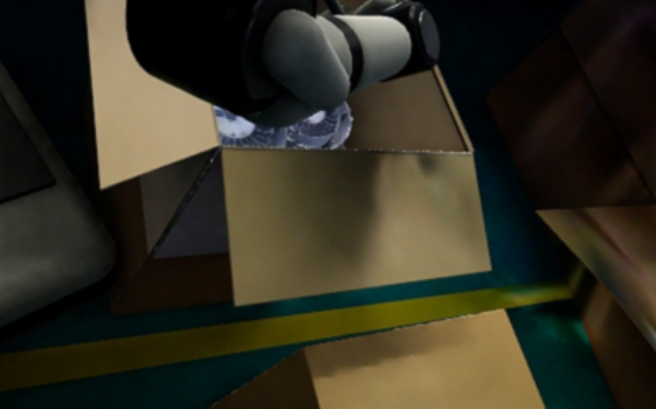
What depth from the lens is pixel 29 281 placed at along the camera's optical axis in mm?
763

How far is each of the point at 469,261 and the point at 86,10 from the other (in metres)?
0.498

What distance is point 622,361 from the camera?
4.836ft

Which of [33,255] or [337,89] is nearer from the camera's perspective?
[337,89]

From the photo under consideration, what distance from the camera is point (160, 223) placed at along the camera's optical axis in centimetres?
71.3

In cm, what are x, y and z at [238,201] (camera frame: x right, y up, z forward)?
(-8.4, 0.3, 55.9)

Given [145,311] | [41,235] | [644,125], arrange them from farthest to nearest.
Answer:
[644,125], [145,311], [41,235]

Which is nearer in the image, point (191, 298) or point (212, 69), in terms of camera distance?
point (212, 69)

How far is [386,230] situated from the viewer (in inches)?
25.62

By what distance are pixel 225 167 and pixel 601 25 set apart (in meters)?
1.294

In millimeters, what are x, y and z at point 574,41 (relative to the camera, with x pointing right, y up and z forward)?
(654, 432, 1555)

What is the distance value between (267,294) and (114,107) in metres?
0.221

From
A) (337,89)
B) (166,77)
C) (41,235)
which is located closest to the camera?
(166,77)

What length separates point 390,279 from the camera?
2.097 feet

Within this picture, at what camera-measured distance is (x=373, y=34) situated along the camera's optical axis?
0.448 metres

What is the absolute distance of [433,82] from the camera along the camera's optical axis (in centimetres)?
80.9

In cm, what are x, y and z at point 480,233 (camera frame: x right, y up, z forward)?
(18.9, -3.6, 73.1)

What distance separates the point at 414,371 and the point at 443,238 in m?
0.168

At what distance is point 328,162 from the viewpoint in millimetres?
627

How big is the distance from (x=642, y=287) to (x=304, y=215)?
3.247 ft

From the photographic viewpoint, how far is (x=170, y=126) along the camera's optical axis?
0.547 metres

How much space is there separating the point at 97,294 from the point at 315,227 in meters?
0.465

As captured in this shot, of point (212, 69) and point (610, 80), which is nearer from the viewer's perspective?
point (212, 69)
